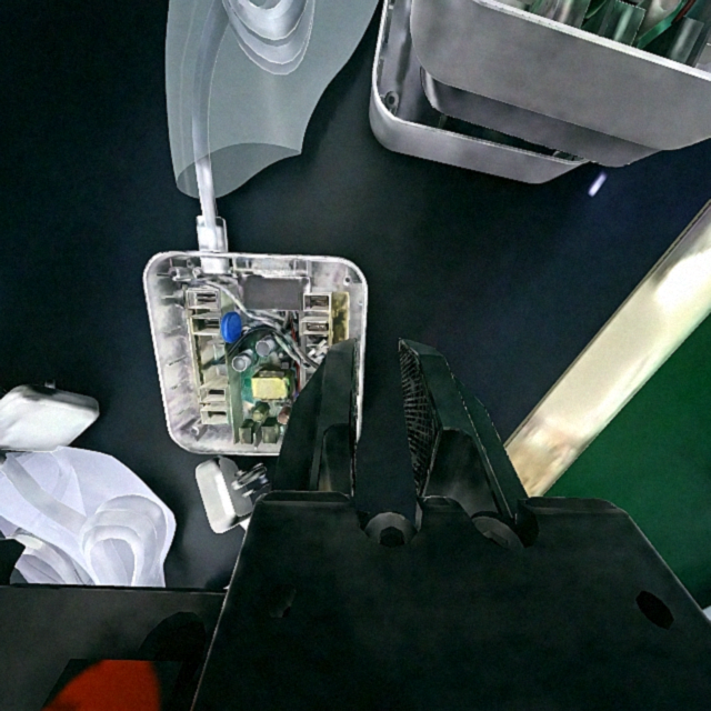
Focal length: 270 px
- How far is point <641, 152> away from point <33, 106> (centimetres)?
- Approximately 25.6 centimeters.
- Judge whether point <641, 152> lies more than 24 centimeters away from the camera.
- No.
- If you stretched a string from point <84, 434> straight to point <602, 82>, how long would it be (centimetres)?
- Approximately 27.8 centimeters.
- So is point <106, 172> further from the camera than 7 centimeters, would you say?
- Yes.
- Does point <602, 82> lie farther from the camera than point <47, 133>?
- No.
